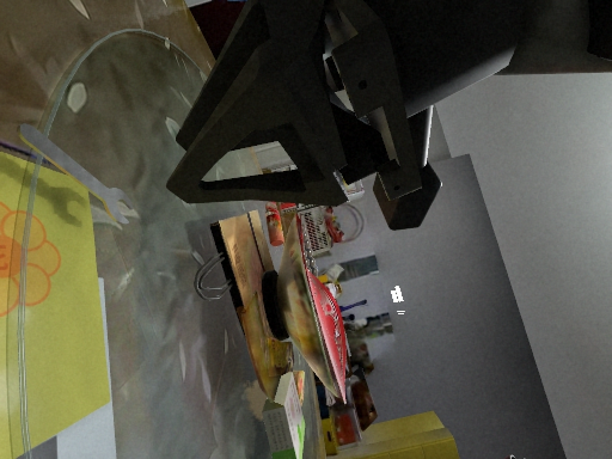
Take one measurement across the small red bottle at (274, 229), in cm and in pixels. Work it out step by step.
Real span ≈ 10.4 cm
Endpoints: (271, 208), (277, 246)
Apparent span = √((277 − 271)² + (246 − 208)²) = 38 px
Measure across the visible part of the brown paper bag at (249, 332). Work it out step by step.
Real span ≈ 23.6 cm
Endpoints: (218, 221), (268, 399)
Apparent span = √((268 − 218)² + (399 − 221)²) = 185 px
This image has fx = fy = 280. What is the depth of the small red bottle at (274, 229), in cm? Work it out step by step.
Depth = focal length × real span / apparent span = 280 × 10.4 / 38 = 76.6 cm
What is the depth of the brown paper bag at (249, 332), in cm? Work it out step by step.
Depth = focal length × real span / apparent span = 280 × 23.6 / 185 = 35.7 cm
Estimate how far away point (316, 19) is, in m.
0.091
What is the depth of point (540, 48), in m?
0.102
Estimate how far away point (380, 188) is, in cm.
19.2
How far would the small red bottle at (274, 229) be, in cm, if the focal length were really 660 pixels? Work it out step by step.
Depth = focal length × real span / apparent span = 660 × 10.4 / 38 = 180.6 cm
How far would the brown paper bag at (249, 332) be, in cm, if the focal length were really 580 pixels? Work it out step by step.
Depth = focal length × real span / apparent span = 580 × 23.6 / 185 = 74.0 cm
